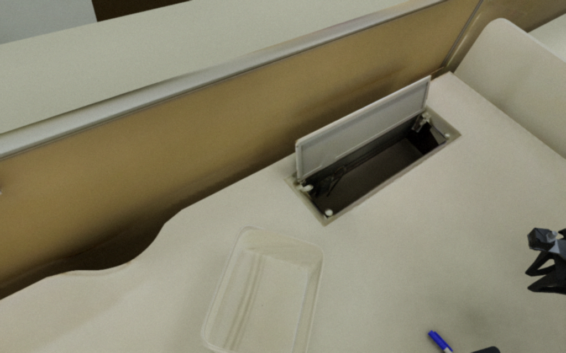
What's the camera's distance to the grey cable tray lid at <414, 100>?
Around 95.4 centimetres

how far away is the surface at <217, 149> from the camera in this shot
Around 72.4 centimetres

Depth to the surface at <555, 333>, please.
Around 69.9 centimetres

How far into the scene is the clear plastic box at <282, 283>, counting from the camera?
Around 67.0 centimetres

Estimate how far from the lens the surface at <38, 206> is.
Around 54.0 centimetres

What is the direct line distance between the surface at <493, 321> and the grey cable tray lid at <414, 100>?
Around 53.8 centimetres

Compute the depth of the surface at <493, 321> in camera coordinates.
Around 69.3 centimetres

